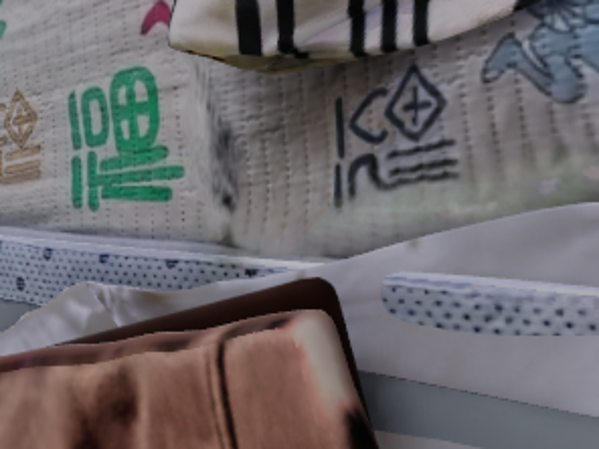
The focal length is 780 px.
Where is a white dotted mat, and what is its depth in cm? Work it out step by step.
Pixel: (31, 263)
Edges: (28, 303), (34, 239)
Span in pixels = √((34 − 28)² + (303 − 239)²) = 64 px
Actual span ≈ 4.3 cm
Depth = focal length × actual span / span in pixels = 780 × 4.3 / 64 = 52.4 cm
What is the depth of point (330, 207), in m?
0.370
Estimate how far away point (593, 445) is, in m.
0.276
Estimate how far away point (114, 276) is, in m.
0.459
